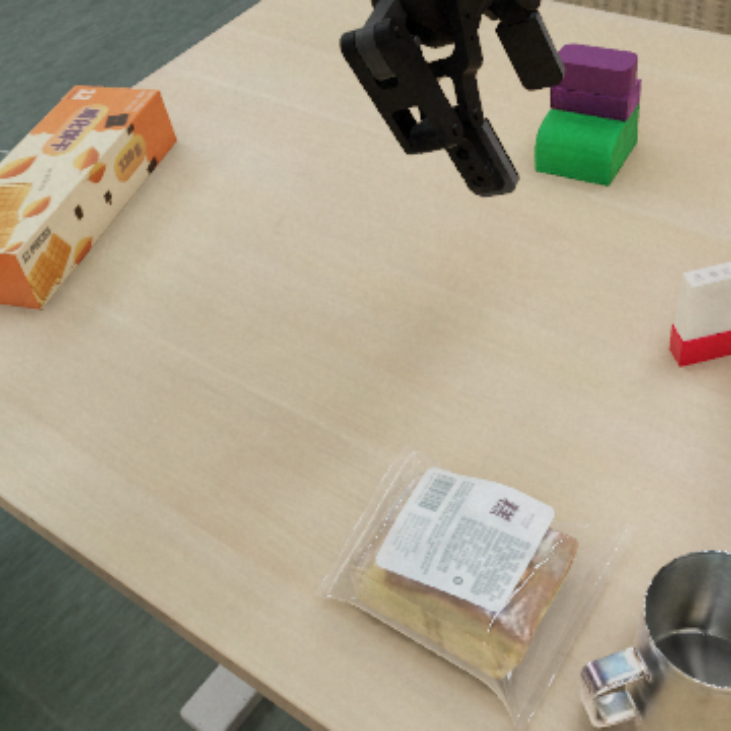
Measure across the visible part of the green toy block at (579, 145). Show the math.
Actual span ~ 8.2 cm
Edge pixels: (534, 145), (635, 145)
Apparent span = 635 - 534 = 101 px
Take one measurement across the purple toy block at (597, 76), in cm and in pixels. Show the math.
Actual span ~ 5.0 cm
Edge pixels: (591, 115), (603, 46)
Apparent span = sqrt((603 - 591)**2 + (115 - 46)**2) = 70 px
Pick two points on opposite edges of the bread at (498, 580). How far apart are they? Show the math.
Actual span ~ 13.3 cm
Edge pixels: (367, 503), (580, 629)
Apparent span = sqrt((580 - 367)**2 + (629 - 503)**2) = 247 px
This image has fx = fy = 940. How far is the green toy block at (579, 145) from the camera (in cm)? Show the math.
Distance = focal length * actual span / apparent span = 940 * 8.2 / 101 = 76.3 cm
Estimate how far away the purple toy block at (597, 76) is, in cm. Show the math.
Distance = focal length * actual span / apparent span = 940 * 5.0 / 70 = 67.1 cm
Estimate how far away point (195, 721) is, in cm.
120.1
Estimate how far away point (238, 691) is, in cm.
122.2
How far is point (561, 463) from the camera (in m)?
0.549
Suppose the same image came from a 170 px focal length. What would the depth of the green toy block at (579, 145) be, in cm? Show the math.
Distance = focal length * actual span / apparent span = 170 * 8.2 / 101 = 13.8 cm
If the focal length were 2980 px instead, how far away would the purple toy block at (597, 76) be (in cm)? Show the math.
Distance = focal length * actual span / apparent span = 2980 * 5.0 / 70 = 212.9 cm
